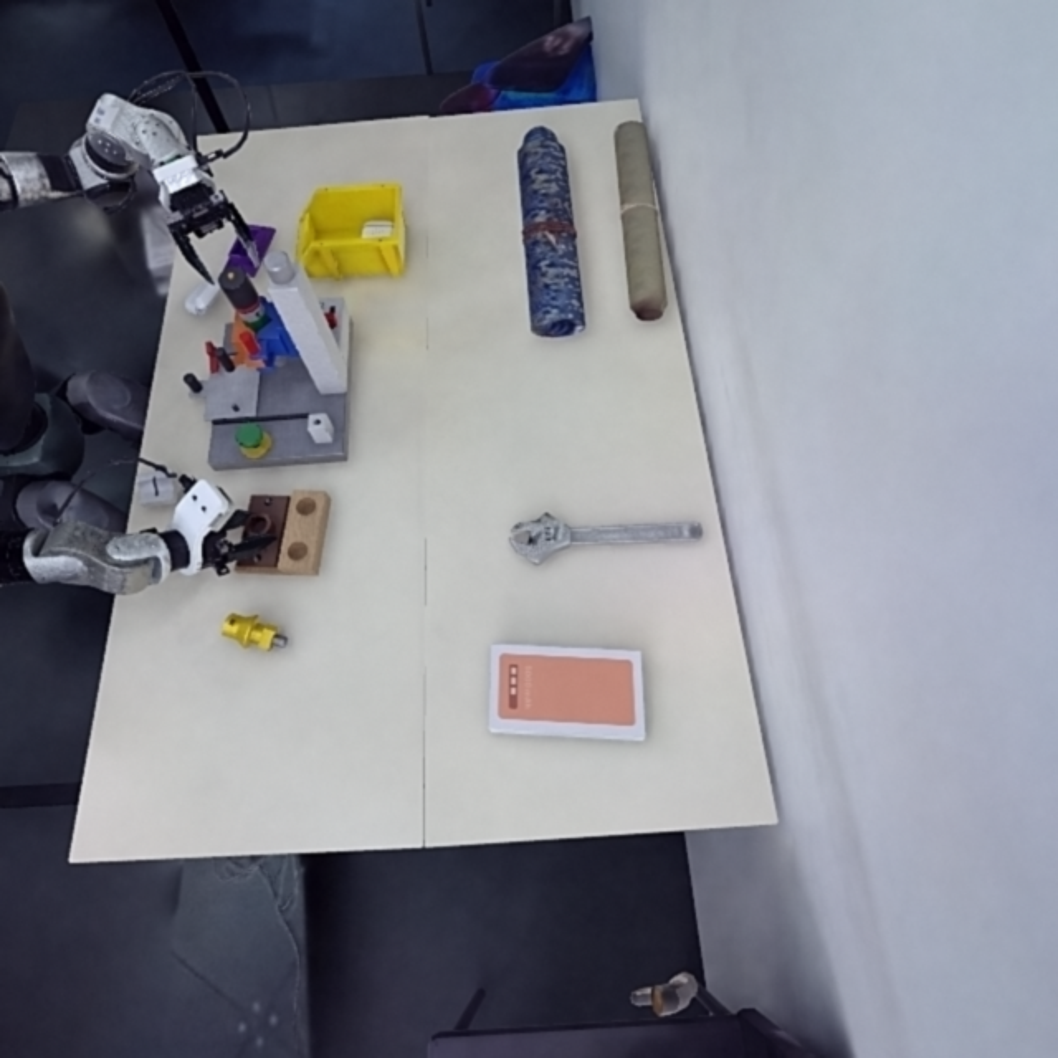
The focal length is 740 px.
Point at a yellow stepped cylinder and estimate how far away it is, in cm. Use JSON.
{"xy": [266, 637], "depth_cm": 90.5}
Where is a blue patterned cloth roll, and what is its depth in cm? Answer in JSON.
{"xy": [546, 200], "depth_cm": 116.8}
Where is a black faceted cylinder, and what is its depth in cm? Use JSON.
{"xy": [233, 288], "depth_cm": 85.9}
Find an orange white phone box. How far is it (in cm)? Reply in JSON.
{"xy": [597, 710], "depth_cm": 85.4}
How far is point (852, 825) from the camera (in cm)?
65.1
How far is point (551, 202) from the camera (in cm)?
116.6
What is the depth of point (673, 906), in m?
1.45
